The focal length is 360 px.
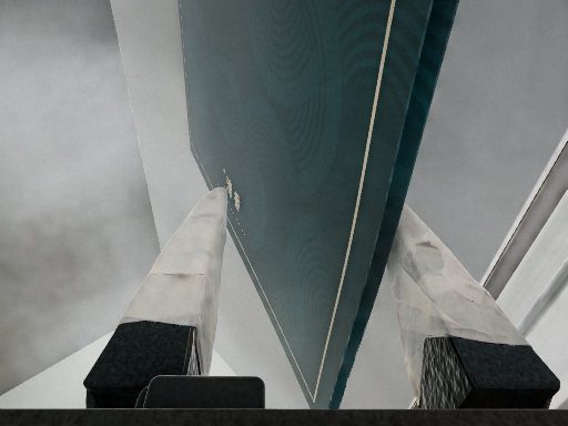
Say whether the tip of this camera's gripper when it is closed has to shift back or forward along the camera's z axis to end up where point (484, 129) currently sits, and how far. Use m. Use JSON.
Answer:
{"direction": "forward", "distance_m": 0.057}

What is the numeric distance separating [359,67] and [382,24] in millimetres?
13

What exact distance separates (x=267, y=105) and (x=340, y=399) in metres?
0.139

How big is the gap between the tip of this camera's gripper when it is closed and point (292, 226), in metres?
0.043

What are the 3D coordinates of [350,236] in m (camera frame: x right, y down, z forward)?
(0.022, 0.008, 0.119)

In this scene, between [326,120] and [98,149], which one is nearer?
[326,120]

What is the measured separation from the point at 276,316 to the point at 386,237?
0.130 m

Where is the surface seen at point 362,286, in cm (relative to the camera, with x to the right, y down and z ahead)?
(2.5, 2.4, 11.8)

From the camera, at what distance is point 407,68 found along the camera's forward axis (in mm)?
77

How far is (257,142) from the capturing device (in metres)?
0.194

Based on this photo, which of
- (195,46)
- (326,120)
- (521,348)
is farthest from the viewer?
(195,46)

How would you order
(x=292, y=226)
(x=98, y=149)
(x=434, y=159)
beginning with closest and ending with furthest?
(x=292, y=226) → (x=434, y=159) → (x=98, y=149)

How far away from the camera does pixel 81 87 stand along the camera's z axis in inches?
17.68

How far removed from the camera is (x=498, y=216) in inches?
7.66

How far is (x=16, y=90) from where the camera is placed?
15.94 inches

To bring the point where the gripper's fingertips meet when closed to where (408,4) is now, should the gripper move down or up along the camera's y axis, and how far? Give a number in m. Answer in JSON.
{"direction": "up", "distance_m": 0.042}

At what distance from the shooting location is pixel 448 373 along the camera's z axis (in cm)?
7.4

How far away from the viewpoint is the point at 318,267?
0.486ft

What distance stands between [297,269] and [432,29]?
11.8cm

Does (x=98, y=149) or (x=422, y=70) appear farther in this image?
(x=98, y=149)

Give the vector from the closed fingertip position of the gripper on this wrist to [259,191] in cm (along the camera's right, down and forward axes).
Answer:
(-2.1, -1.2, 8.3)

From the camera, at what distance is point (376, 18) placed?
83 millimetres

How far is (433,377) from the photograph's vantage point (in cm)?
8.1

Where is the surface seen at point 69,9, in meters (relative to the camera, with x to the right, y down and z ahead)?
(-0.237, -0.225, 0.403)

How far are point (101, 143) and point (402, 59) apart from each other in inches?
19.98

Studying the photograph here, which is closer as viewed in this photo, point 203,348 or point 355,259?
point 203,348

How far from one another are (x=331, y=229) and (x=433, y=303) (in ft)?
0.178
